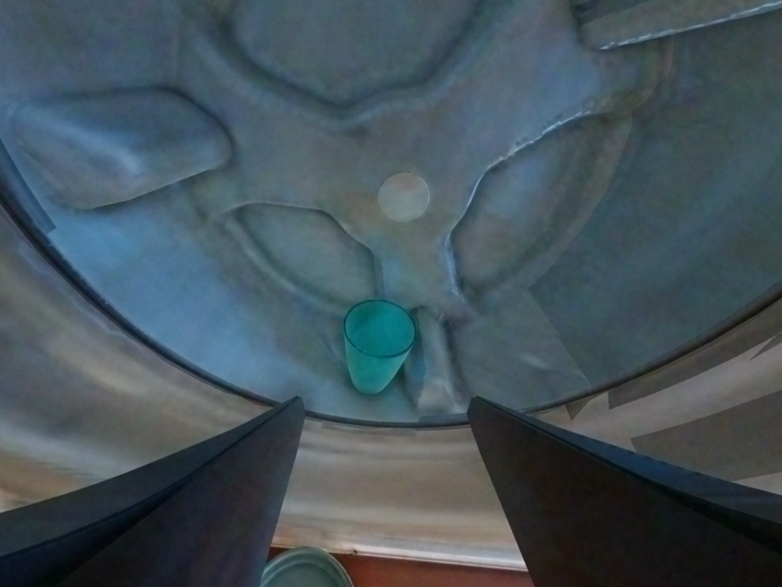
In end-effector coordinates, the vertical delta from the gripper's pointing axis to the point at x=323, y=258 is 1.8 cm up.
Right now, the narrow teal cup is 6.9 cm from the gripper tips.
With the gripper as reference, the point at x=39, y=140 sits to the left.
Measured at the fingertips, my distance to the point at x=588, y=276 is 13.0 cm.
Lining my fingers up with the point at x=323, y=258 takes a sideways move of 3.9 cm to the left.
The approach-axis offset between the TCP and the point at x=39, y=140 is 1.6 cm.
